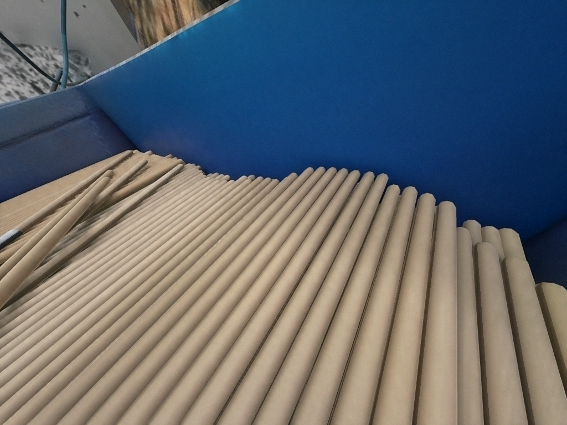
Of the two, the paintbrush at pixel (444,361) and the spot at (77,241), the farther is the spot at (77,241).
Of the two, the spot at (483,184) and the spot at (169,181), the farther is the spot at (169,181).
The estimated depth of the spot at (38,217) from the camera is 5.4 inches.
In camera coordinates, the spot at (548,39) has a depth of 1.6 inches.
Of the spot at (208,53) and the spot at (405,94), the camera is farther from the spot at (208,53).
